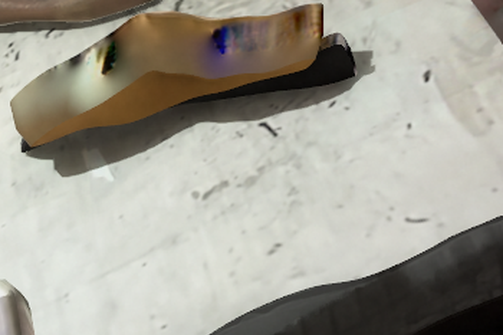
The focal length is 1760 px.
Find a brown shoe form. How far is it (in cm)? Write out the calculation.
Location: (227, 63)
Endpoints: (13, 98), (323, 29)
Apparent size = √((323 - 13)² + (98 - 29)²) = 318 px
Physical size ≈ 19.4 cm
Depth = focal length × physical size / apparent size = 1760 × 19.4 / 318 = 107.4 cm
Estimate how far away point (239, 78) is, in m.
1.012
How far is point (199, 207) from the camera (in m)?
0.993
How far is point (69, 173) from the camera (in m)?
1.068
